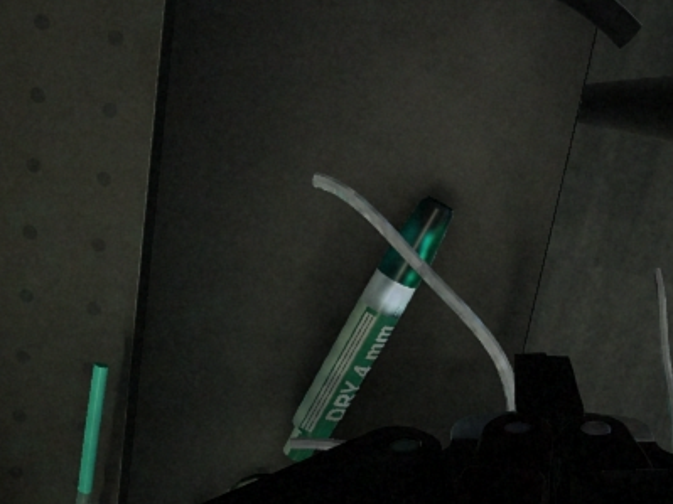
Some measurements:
(1) At what distance from the camera does point (356, 81) appear? A rough figure will do.
Solution: 0.32 meters
(2) What distance separates point (235, 214) from the camera? A rough figure will do.
Solution: 0.34 meters
(3) Tell me the distance from the viewpoint to the green marker at (373, 322). A rough figure will do.
Solution: 0.32 meters
